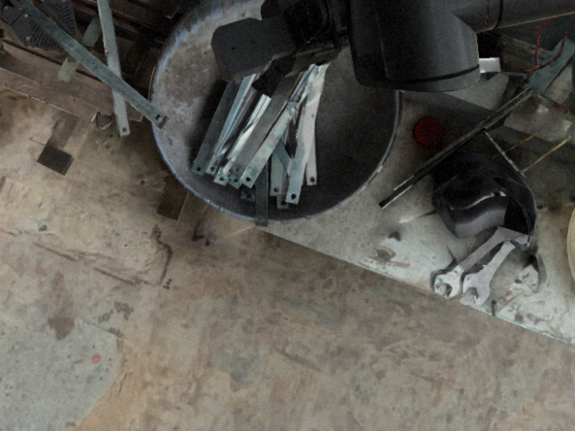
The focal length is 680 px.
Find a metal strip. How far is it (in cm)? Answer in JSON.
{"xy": [248, 131], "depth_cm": 91.9}
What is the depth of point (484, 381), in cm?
161.4
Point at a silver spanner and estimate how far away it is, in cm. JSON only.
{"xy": [460, 272], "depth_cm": 96.1}
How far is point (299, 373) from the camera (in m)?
1.60
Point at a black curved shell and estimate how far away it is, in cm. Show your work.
Location: (487, 194)
Edge pixels: (432, 189), (536, 208)
Apparent size = sqrt((536 - 432)^2 + (208 - 189)^2) = 106 px
Real size ≈ 14.7 cm
Depth = focal length * real size / apparent size = 680 * 14.7 / 106 = 94.3 cm
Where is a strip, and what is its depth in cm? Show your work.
Location: (312, 106)
Edge pixels: (292, 202), (317, 80)
Apparent size = sqrt((317 - 292)^2 + (202 - 80)^2) = 125 px
Real size ≈ 17.5 cm
Depth = focal length * real size / apparent size = 680 * 17.5 / 125 = 95.2 cm
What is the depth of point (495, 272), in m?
0.97
